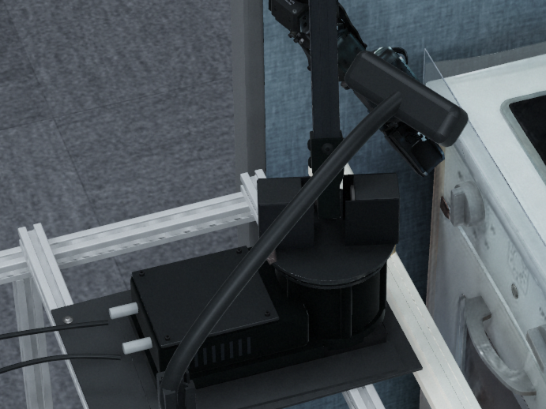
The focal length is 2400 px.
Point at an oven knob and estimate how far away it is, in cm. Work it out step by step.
Location: (462, 208)
Opposite edges: (467, 180), (467, 227)
Size in the image = 227 - 180 = 47 px
True size ≈ 4.2 cm
Depth = focal length · true size / size in the image = 2400 · 4.2 / 47 = 214.5 cm
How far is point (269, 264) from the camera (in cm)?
188.7
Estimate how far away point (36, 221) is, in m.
2.914
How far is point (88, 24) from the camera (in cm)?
319.8
